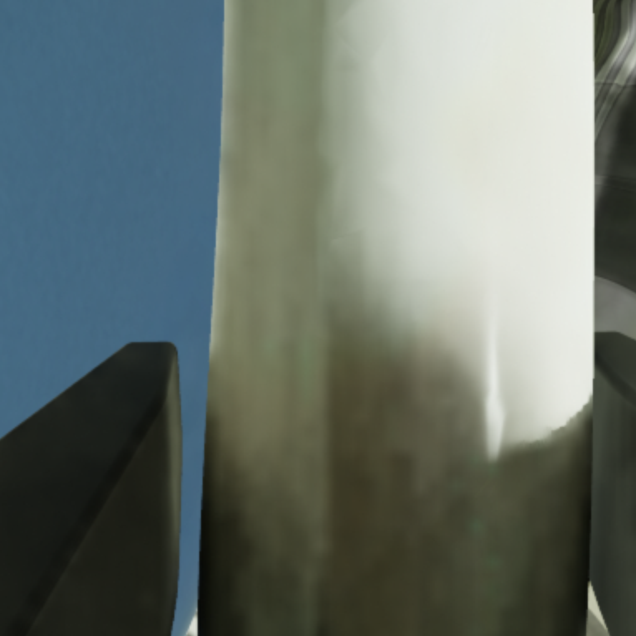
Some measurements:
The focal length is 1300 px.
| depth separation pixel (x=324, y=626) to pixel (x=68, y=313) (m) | 0.185 |
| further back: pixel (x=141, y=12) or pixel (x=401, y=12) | pixel (x=141, y=12) |
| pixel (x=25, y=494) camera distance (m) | 0.074 |
